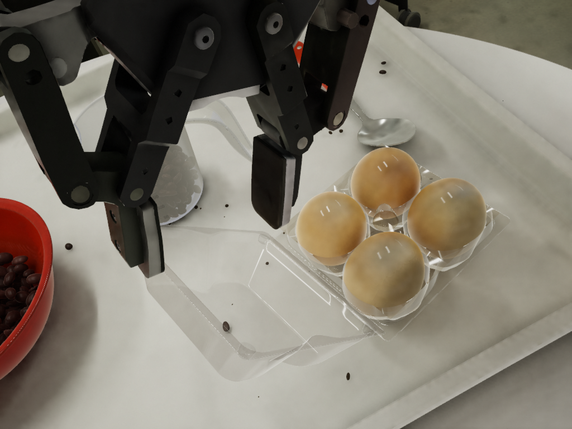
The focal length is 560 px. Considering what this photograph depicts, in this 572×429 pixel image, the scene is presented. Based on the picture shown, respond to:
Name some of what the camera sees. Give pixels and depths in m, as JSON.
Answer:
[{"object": "egg carton", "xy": [250, 313], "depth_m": 0.315}, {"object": "spoon", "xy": [373, 136], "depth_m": 0.450}]

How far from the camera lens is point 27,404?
0.371 meters

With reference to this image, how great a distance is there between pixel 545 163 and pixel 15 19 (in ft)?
1.090

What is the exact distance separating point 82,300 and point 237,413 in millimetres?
154

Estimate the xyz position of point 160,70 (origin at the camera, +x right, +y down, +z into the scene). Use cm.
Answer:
(-3.8, -4.4, 17.0)

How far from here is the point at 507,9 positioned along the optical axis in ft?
5.434

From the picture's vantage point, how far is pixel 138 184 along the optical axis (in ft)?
0.617

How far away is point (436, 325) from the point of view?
0.345 metres

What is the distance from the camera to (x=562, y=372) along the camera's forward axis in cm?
31.8

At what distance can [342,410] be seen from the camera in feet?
1.069

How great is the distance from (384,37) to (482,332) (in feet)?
0.940

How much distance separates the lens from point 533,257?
0.360 m

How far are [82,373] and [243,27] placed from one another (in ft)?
0.933

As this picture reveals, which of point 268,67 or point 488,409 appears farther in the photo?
point 488,409

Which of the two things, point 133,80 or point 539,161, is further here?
point 539,161

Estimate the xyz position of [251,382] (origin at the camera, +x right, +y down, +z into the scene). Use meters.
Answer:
(-0.022, 0.104, 0.348)

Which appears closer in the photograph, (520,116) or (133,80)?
(133,80)

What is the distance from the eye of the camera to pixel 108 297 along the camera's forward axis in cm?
41.1
